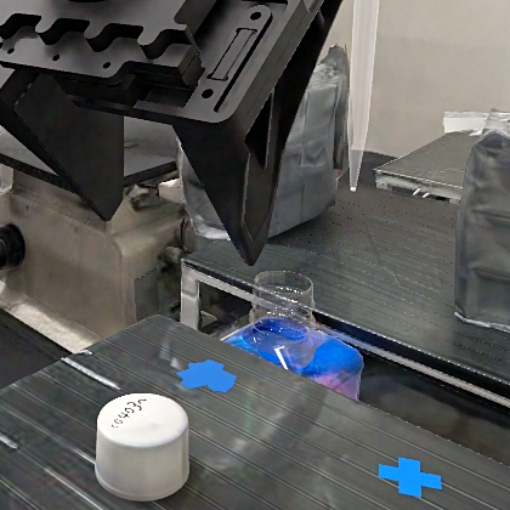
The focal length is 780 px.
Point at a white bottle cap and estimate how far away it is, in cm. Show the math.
Location: (131, 468)
Edges: (142, 393), (142, 501)
Apparent size = 501 − 393 = 108 px
Actual size ≈ 4.5 cm
Depth = focal length × actual size / apparent size = 780 × 4.5 / 108 = 32.5 cm
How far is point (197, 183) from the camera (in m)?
0.616
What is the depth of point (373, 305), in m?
0.499
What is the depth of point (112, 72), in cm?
21.5
